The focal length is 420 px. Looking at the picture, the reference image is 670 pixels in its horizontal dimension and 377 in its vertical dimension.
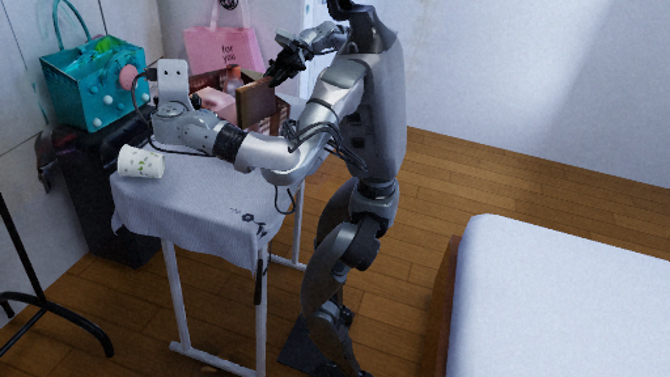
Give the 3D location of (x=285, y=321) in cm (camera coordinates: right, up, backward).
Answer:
(-18.2, -49.3, -155.3)

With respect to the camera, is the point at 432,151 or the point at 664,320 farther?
the point at 432,151

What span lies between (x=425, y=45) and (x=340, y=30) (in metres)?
1.694

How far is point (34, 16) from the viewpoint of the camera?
123.8 centimetres

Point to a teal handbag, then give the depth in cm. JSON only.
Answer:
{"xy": [96, 98], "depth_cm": 129.0}

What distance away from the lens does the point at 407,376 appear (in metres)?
1.433

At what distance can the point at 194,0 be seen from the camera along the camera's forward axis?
1.760 meters

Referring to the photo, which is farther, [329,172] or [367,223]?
[329,172]

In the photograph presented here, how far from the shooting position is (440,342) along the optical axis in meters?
1.178

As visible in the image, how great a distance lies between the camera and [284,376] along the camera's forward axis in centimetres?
138.5

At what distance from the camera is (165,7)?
181.7 centimetres

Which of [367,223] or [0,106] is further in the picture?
[0,106]

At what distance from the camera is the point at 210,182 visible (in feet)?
3.101

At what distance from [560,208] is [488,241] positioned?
130.5cm

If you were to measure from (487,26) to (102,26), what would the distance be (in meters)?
1.978

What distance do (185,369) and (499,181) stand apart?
1940 mm

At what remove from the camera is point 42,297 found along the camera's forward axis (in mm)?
1279

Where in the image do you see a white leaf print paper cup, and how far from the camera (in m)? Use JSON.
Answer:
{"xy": [138, 165], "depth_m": 0.894}

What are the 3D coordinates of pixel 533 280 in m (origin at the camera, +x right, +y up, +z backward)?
(0.552, -0.257, -1.165)
